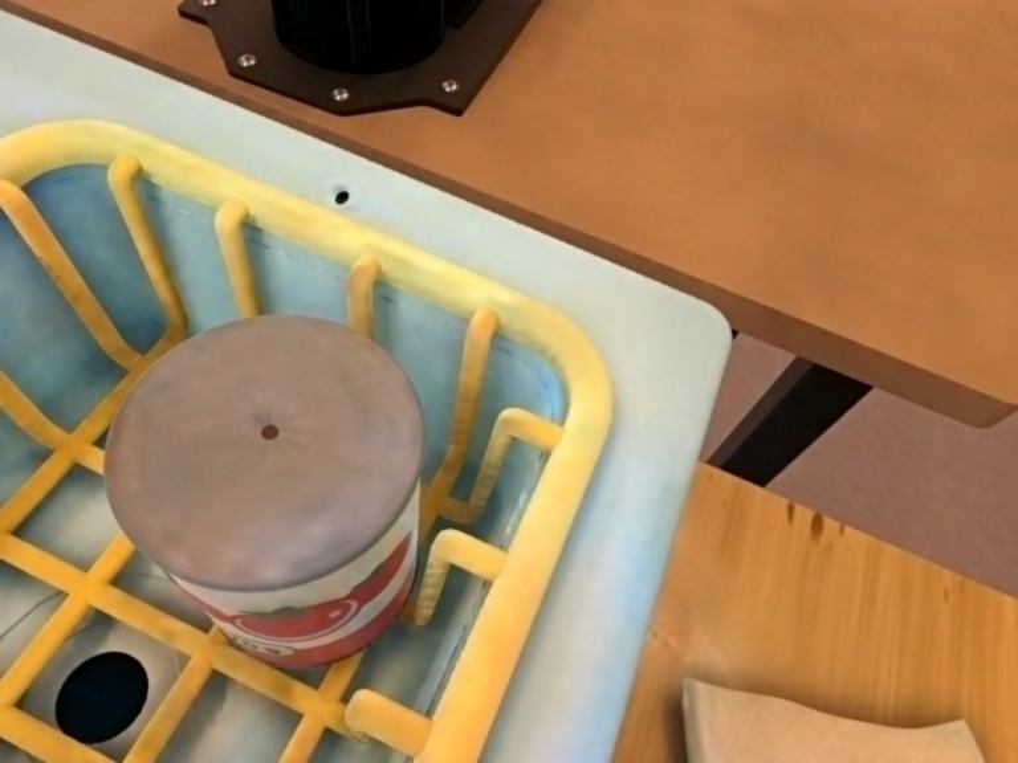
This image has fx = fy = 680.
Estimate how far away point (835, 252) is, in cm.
31.7
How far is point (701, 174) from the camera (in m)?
0.335
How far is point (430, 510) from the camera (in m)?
0.159
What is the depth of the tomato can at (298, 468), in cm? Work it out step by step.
Real size ≈ 4.3 cm
Edges: (180, 586), (401, 368)
Size in the image = √((401 - 180)² + (586 - 368)²) = 310 px
Depth = focal length × real size / size in the image = 680 × 4.3 / 310 = 9.4 cm
